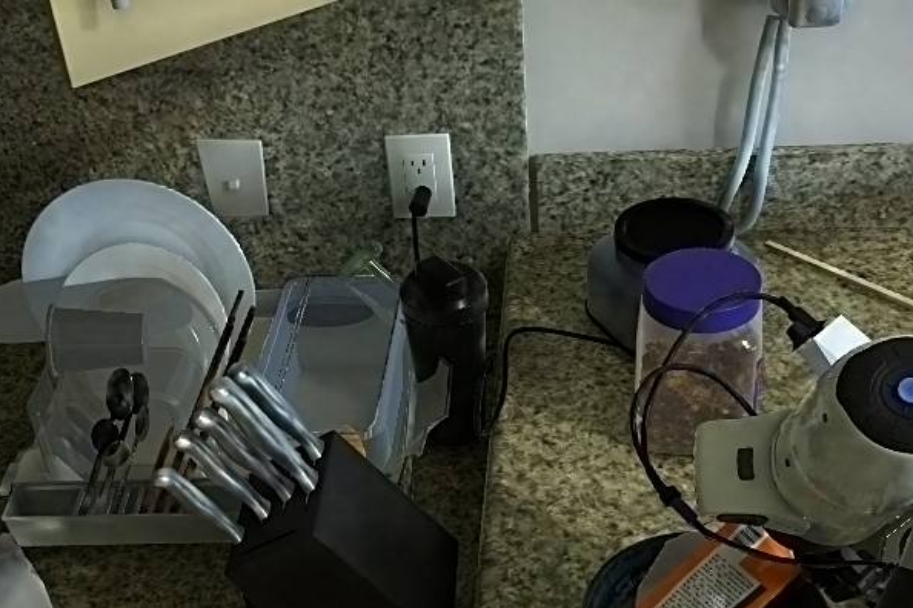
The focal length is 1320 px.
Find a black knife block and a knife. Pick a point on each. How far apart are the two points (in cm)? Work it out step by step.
Black knife block: pixel (303, 570), depth ≈ 111.7 cm
Knife: pixel (235, 439), depth ≈ 111.5 cm
Gap in the image plane ≈ 12.5 cm
Depth gap = 111.7 − 111.5 = 0.2 cm
Total distance = √(gap in the image plane² + depth gap²) = √(12.5² + 0.2²) = 12.5 cm
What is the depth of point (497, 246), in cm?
161.6
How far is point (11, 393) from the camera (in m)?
1.65
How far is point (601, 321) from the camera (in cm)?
141.4
